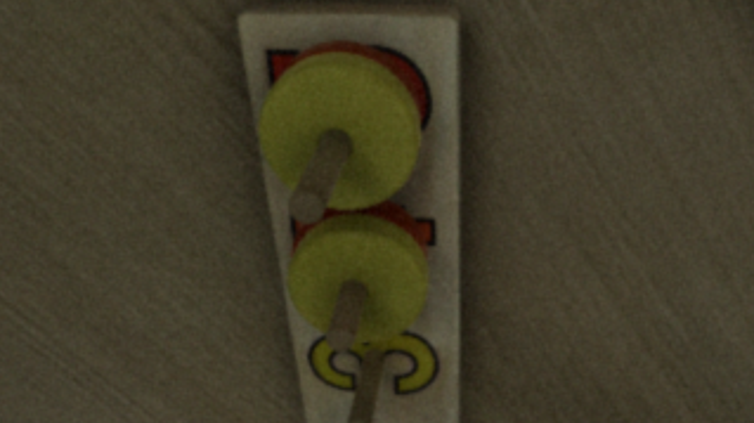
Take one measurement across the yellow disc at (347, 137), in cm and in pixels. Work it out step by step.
True size ≈ 3.6 cm
Opposite edges: (283, 73), (399, 188)
Apparent size = √((399 - 283)² + (188 - 73)²) = 163 px
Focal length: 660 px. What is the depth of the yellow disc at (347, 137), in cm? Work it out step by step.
Distance from the camera = focal length · true size / apparent size = 660 · 3.6 / 163 = 14.6 cm
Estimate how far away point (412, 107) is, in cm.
15.2
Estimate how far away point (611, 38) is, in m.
0.171
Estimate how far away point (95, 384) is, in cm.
24.2
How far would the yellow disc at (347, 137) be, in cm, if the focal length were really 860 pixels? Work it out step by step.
Distance from the camera = focal length · true size / apparent size = 860 · 3.6 / 163 = 19.0 cm
